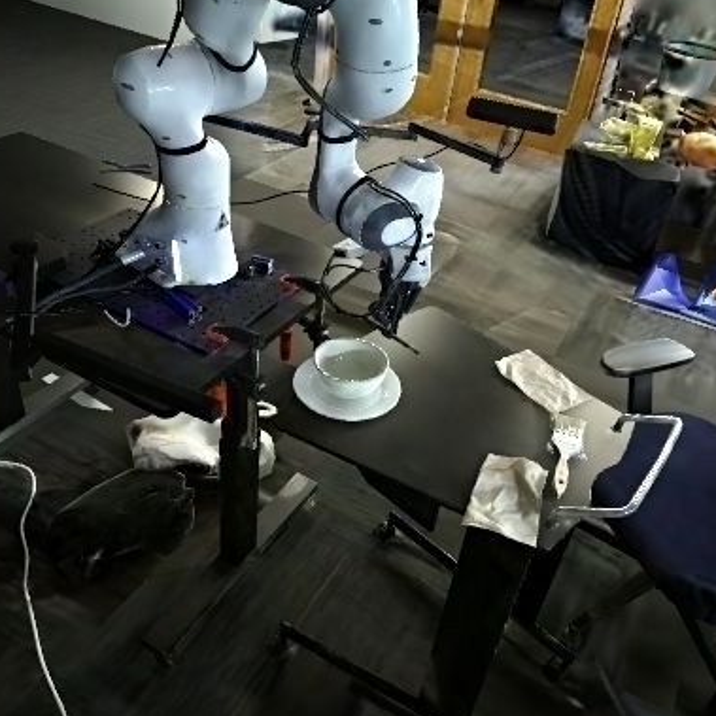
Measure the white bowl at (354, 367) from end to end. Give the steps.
True size ≈ 12.9 cm
Edge pixels: (314, 368), (389, 368)
Size in the image = 389 − 314 = 75 px
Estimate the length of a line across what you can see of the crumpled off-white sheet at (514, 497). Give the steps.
True size ≈ 10.4 cm
Edge pixels: (474, 485), (542, 506)
Size in the image = √((542 − 474)² + (506 − 485)²) = 71 px
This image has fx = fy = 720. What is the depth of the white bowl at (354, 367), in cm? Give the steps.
Distance from the camera = focal length × true size ÷ size in the image = 720 × 12.9 ÷ 75 = 123.8 cm
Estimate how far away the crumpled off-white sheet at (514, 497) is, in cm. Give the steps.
Distance from the camera = focal length × true size ÷ size in the image = 720 × 10.4 ÷ 71 = 105.5 cm
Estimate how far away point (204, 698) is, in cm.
153.7
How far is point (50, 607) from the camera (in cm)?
166.7
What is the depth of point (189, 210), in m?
1.20
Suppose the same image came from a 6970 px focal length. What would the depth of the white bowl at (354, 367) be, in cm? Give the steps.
Distance from the camera = focal length × true size ÷ size in the image = 6970 × 12.9 ÷ 75 = 1198.8 cm
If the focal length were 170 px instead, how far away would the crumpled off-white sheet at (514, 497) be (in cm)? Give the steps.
Distance from the camera = focal length × true size ÷ size in the image = 170 × 10.4 ÷ 71 = 24.9 cm
